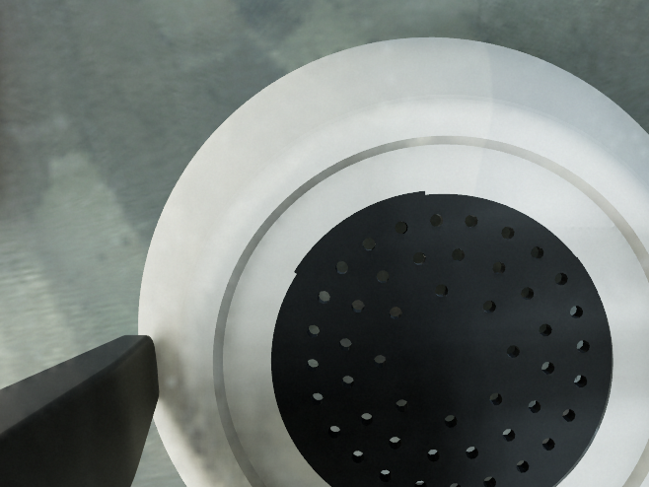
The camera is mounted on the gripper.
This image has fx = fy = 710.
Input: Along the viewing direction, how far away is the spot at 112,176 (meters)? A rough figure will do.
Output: 0.25 meters
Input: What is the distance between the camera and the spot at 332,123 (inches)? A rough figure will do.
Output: 4 inches
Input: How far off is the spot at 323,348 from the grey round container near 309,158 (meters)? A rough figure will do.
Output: 0.03 meters
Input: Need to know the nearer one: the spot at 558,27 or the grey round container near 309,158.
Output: the grey round container near 309,158
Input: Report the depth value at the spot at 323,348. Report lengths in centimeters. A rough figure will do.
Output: 10 centimeters
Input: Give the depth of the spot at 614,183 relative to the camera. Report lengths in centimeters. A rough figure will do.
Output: 9 centimeters
